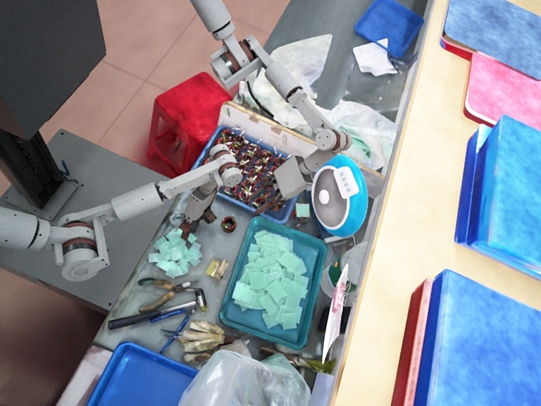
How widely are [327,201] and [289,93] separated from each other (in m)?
0.36

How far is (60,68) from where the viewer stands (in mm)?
725

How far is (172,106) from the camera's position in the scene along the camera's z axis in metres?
1.62

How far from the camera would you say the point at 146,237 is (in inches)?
57.30

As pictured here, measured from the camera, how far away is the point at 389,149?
1.17 meters

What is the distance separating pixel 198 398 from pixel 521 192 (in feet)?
2.19

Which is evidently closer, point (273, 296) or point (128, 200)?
point (128, 200)

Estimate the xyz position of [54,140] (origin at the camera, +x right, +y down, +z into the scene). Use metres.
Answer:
(-0.867, -0.250, 1.538)

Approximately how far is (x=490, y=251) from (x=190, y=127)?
1.30 meters

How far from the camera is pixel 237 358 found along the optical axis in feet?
2.50

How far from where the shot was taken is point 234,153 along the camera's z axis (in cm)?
123.7

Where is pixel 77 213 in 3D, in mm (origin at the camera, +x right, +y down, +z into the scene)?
(-401, 23, 798)

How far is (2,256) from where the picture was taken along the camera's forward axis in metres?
1.31

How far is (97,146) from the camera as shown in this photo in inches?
61.75

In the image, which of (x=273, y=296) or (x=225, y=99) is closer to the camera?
(x=273, y=296)

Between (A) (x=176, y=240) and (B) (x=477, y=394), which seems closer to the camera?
(B) (x=477, y=394)

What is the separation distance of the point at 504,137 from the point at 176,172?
1.53m
